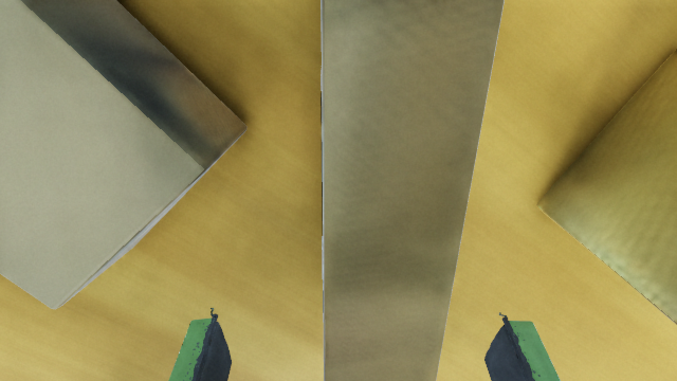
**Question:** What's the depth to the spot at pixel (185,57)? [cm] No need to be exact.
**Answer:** 19 centimetres

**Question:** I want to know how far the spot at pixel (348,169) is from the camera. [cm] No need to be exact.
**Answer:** 10 centimetres

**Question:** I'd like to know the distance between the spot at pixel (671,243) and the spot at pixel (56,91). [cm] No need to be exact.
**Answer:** 25 centimetres

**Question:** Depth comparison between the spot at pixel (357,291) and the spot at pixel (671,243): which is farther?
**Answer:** the spot at pixel (671,243)

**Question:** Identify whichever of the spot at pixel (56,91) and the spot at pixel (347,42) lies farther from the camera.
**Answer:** the spot at pixel (56,91)

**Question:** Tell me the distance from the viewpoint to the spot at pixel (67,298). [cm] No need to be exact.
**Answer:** 17 centimetres

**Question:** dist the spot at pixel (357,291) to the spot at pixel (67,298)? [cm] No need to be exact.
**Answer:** 15 centimetres

